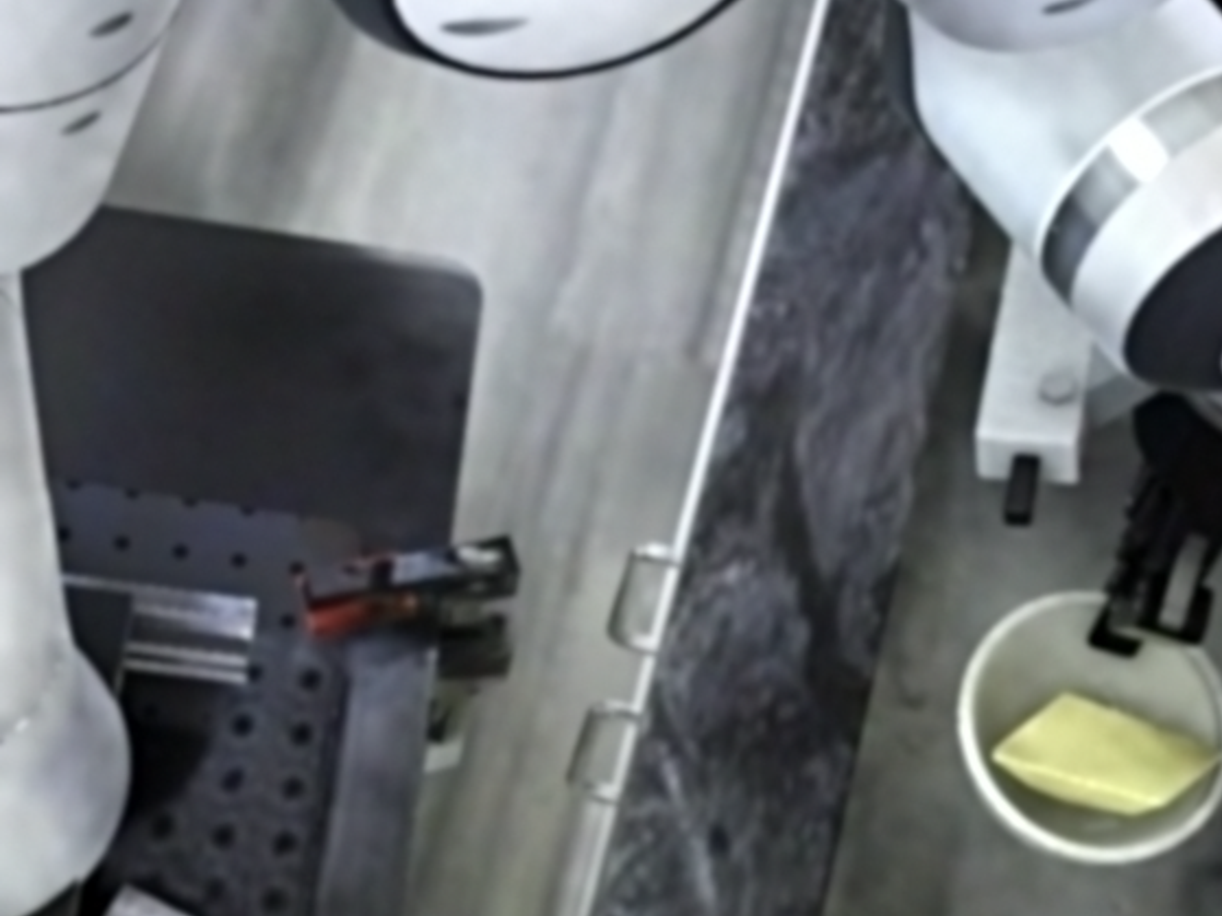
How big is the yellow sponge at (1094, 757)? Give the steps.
True size ≈ 6.8 cm
Opposite edges: (1021, 730), (1182, 789)
Size in the image = √((1182 - 1021)² + (789 - 730)²) = 171 px
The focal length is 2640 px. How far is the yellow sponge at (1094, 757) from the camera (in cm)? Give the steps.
Depth = focal length · true size / size in the image = 2640 · 6.8 / 171 = 105.0 cm
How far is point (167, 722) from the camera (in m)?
1.105
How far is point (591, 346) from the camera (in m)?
2.047
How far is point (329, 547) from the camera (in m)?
1.148
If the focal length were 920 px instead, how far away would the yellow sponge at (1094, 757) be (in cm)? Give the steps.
Depth = focal length · true size / size in the image = 920 · 6.8 / 171 = 36.6 cm
